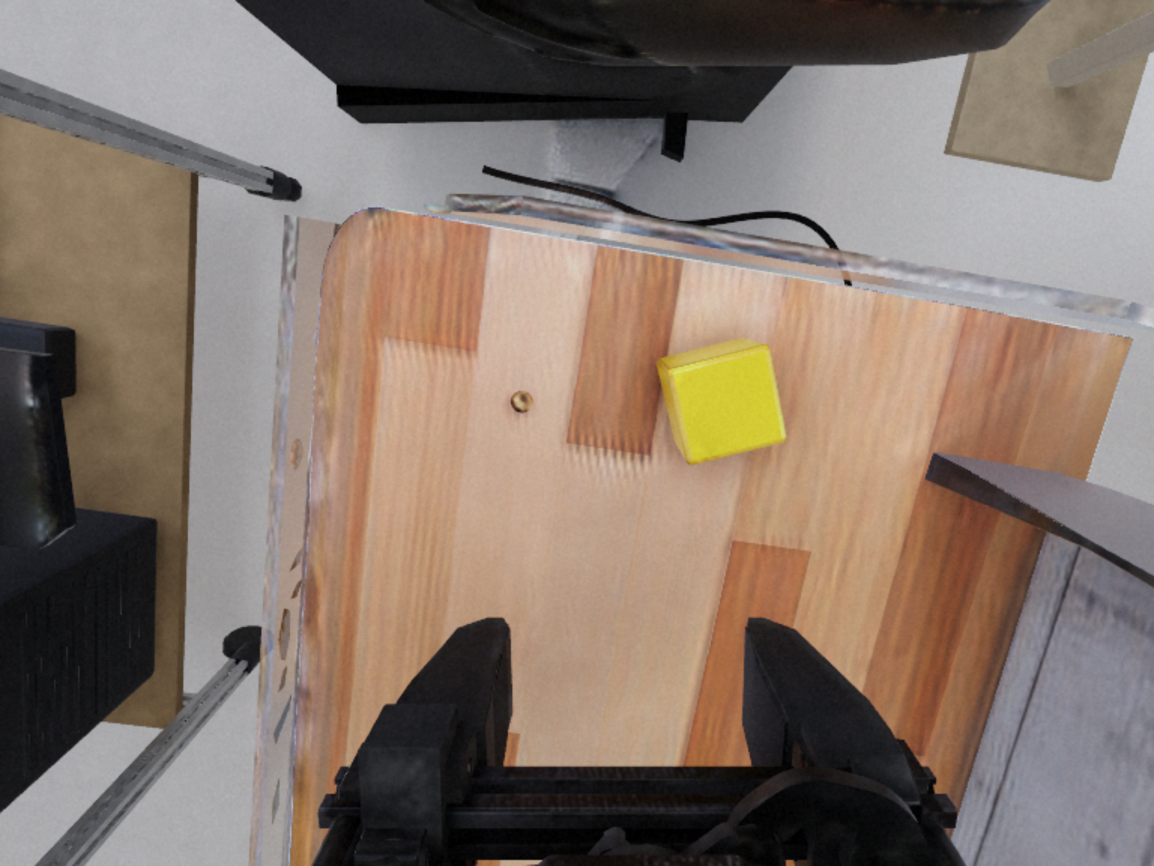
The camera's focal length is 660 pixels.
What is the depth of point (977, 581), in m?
0.23
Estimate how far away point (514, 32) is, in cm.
40.2
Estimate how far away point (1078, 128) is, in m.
0.69
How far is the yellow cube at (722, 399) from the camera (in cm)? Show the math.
Real span ≈ 3.2 cm
Edge pixels: (668, 413), (776, 386)
Span in pixels = √((776 - 668)² + (413 - 386)²) = 111 px
Distance = focal length · real span / span in pixels = 660 · 3.2 / 111 = 19.0 cm
